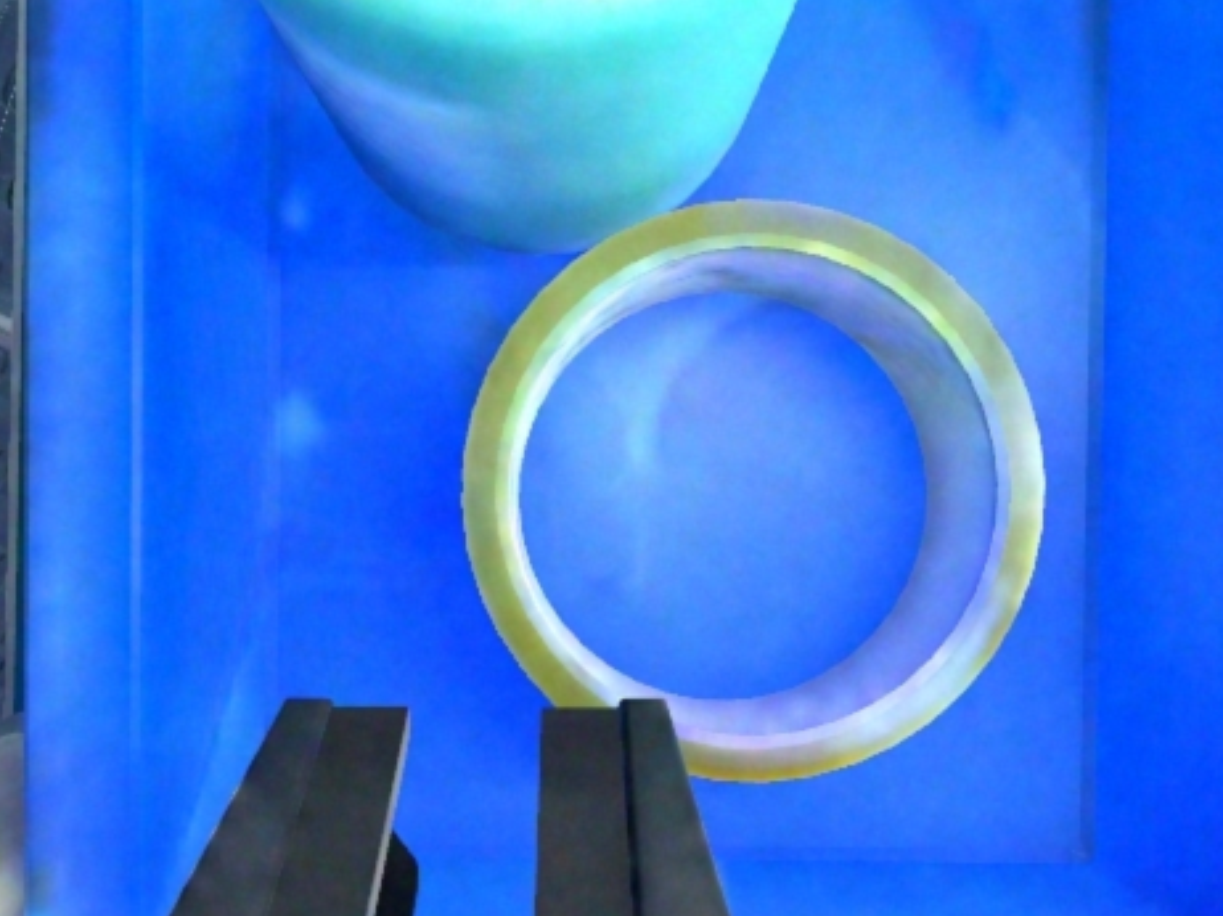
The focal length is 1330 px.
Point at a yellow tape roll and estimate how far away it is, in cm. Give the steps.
Location: (938, 626)
Edge pixels: (497, 352), (1013, 620)
Size in the image = sqrt((1013 - 497)^2 + (620 - 352)^2) = 581 px
True size ≈ 9.0 cm
Distance = focal length * true size / size in the image = 1330 * 9.0 / 581 = 20.6 cm
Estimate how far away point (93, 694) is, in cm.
17.8
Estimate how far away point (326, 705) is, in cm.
12.8
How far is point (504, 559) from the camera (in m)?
0.206
